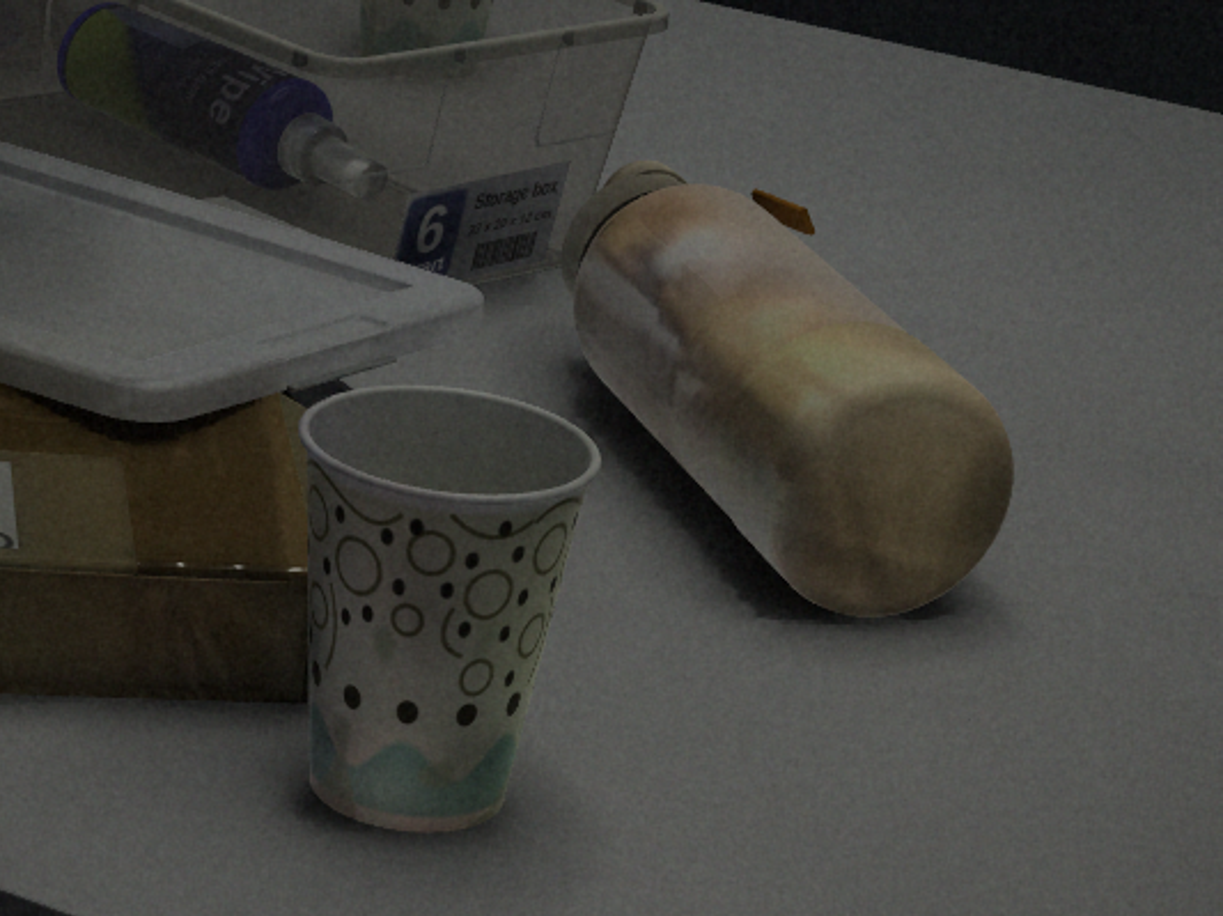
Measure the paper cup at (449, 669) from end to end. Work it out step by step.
Actual span ≈ 13.2 cm
Edge pixels: (449, 388), (449, 830)
Span in pixels = 830 - 388 = 442 px
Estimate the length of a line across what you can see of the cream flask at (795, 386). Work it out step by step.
Actual span ≈ 8.8 cm
Edge pixels: (698, 484), (876, 306)
Span in pixels = √((876 - 698)² + (484 - 306)²) = 252 px
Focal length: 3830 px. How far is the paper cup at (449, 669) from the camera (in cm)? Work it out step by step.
Depth = focal length · actual span / span in pixels = 3830 · 13.2 / 442 = 114.4 cm
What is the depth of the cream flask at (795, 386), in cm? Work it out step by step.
Depth = focal length · actual span / span in pixels = 3830 · 8.8 / 252 = 133.7 cm
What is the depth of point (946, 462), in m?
1.29
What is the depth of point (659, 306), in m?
1.38
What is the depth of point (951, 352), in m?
1.58
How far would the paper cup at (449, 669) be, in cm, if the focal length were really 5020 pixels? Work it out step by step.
Depth = focal length · actual span / span in pixels = 5020 · 13.2 / 442 = 149.9 cm
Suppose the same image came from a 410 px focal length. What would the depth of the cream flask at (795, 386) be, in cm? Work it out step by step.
Depth = focal length · actual span / span in pixels = 410 · 8.8 / 252 = 14.3 cm
